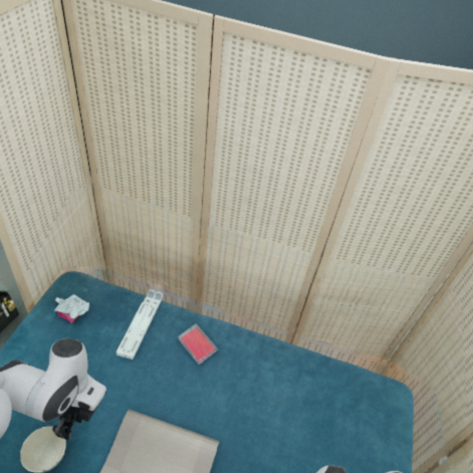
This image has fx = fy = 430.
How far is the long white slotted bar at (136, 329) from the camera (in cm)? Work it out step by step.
True size ≈ 27.4 cm
Edges: (123, 357), (155, 292)
Size in the image = √((155 - 123)² + (357 - 292)²) = 72 px
Distance = focal length × true size / size in the image = 430 × 27.4 / 72 = 163.6 cm
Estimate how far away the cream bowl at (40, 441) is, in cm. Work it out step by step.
True size ≈ 11.3 cm
Edges: (28, 436), (56, 464)
Size in the image = √((56 - 28)² + (464 - 436)²) = 40 px
Distance = focal length × true size / size in the image = 430 × 11.3 / 40 = 121.5 cm
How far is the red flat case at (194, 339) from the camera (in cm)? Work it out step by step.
True size ≈ 12.9 cm
Edges: (186, 330), (208, 357)
Size in the image = √((208 - 186)² + (357 - 330)²) = 35 px
Distance = focal length × true size / size in the image = 430 × 12.9 / 35 = 158.5 cm
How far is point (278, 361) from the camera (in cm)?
155.1
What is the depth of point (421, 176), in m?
1.380
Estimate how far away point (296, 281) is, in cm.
181.1
